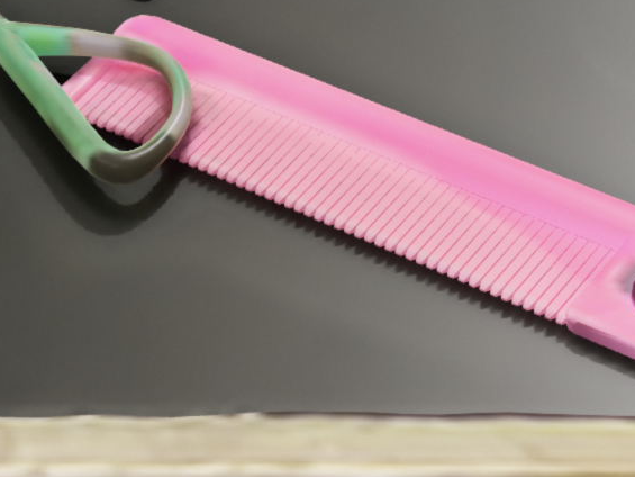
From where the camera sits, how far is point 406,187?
1.589ft

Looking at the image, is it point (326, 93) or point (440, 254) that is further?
point (326, 93)

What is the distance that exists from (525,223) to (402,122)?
0.035 meters

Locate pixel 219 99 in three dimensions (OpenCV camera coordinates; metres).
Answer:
(-0.018, -0.026, 0.508)

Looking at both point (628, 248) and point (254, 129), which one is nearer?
point (628, 248)

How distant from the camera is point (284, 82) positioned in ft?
1.664

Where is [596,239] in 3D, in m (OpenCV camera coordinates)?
(0.047, 0.000, 0.469)

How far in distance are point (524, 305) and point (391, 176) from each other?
0.132 ft

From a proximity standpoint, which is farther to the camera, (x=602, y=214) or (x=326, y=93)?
(x=326, y=93)

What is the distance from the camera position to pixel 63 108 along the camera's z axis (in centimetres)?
50.1

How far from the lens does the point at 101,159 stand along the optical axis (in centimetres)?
49.1

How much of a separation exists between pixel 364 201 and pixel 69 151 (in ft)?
0.182

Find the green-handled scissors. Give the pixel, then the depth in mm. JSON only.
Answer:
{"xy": [32, 77], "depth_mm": 510}

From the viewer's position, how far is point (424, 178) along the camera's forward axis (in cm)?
48.5

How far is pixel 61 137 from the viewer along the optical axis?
499 mm

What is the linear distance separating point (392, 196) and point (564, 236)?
0.032m

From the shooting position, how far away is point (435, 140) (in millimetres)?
491

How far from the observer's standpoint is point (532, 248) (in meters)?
0.469

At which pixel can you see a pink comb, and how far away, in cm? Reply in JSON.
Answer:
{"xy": [519, 223], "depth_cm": 47.4}
